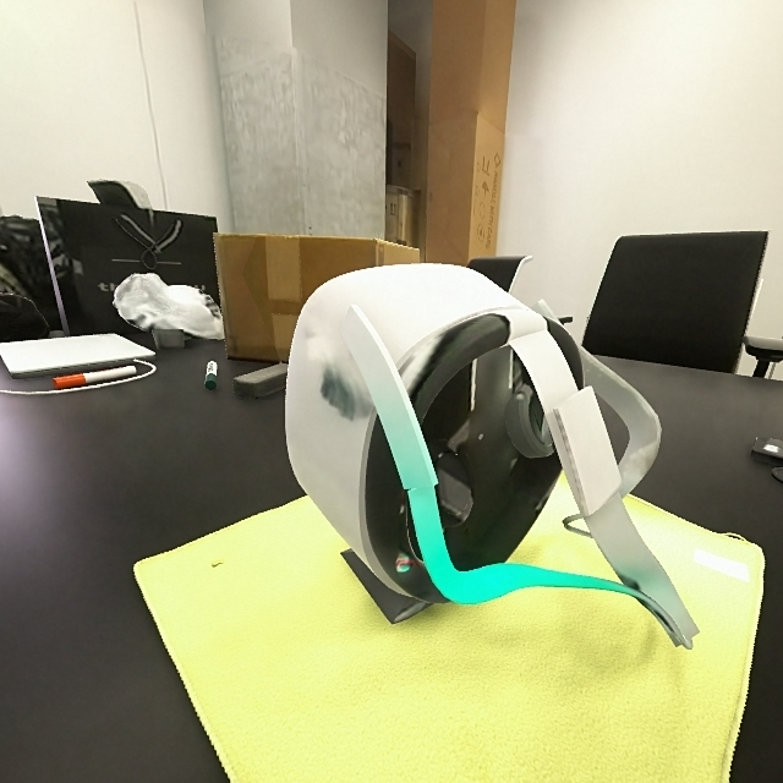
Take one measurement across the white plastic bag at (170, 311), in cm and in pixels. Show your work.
True size ≈ 16.6 cm
Opposite edges: (158, 348), (180, 285)
Size in the image = √((180 − 158)² + (348 − 285)²) = 67 px
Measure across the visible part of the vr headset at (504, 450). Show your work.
True size ≈ 22.6 cm
Opposite edges: (286, 433), (651, 463)
Size in the image = √((651 − 286)² + (463 − 433)²) = 366 px
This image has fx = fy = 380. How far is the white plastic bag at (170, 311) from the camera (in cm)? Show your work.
Depth = focal length × true size / size in the image = 380 × 16.6 / 67 = 94.1 cm
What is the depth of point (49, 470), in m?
0.396
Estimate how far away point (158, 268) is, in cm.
109.2
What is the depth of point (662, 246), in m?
1.281
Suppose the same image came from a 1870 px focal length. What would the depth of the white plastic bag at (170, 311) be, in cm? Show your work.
Depth = focal length × true size / size in the image = 1870 × 16.6 / 67 = 463.3 cm
